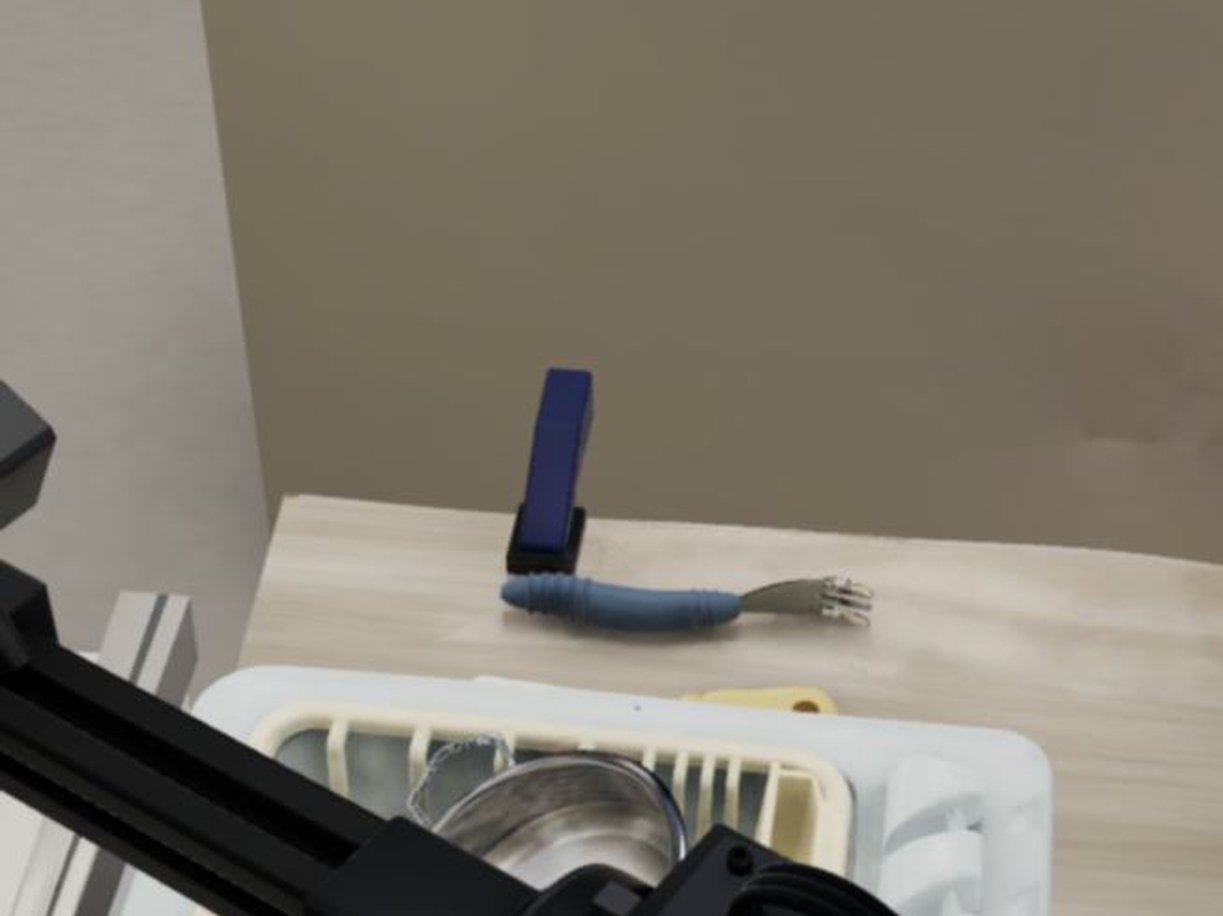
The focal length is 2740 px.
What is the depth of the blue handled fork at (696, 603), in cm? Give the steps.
True span ≈ 13.4 cm
Opposite edges: (505, 601), (871, 606)
Span in the image = sqrt((871 - 505)^2 + (606 - 601)^2) = 366 px
Distance = focal length * true span / span in the image = 2740 * 13.4 / 366 = 100.3 cm
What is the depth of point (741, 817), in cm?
86.6
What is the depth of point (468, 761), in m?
0.865
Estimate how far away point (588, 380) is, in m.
1.054
